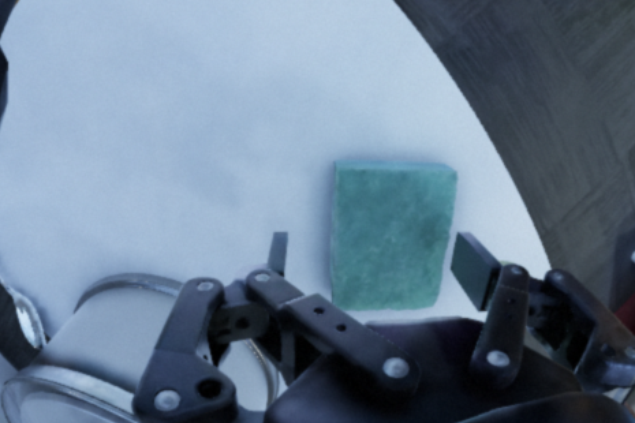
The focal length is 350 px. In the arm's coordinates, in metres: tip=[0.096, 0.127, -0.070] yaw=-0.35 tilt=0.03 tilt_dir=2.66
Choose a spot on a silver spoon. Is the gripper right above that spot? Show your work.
Silver spoon: pixel (37, 333)
Going straight down, the gripper lands at: (370, 238)
Offset right in the picture: about -0.261 m
Offset up in the picture: about -0.104 m
Picture right, in the arm's axes = (cos(yaw), sin(yaw)) = (cos(-0.35), sin(-0.35)) = (0.939, -0.343)
Picture up, in the arm's axes = (-sin(yaw), cos(yaw)) = (0.343, 0.939)
Move = offset right * picture right + offset up * picture up = -0.261 * (0.939, -0.343) + (-0.104) * (0.343, 0.939) = (-0.281, -0.008) m
New position = tip + move = (0.096, 0.127) + (-0.281, -0.008) = (-0.185, 0.119) m
Distance to move = sqrt((-0.281)^2 + (-0.008)^2) = 0.281 m
Lined up (within 0.02 m)? 0.281 >= 0.02, so no
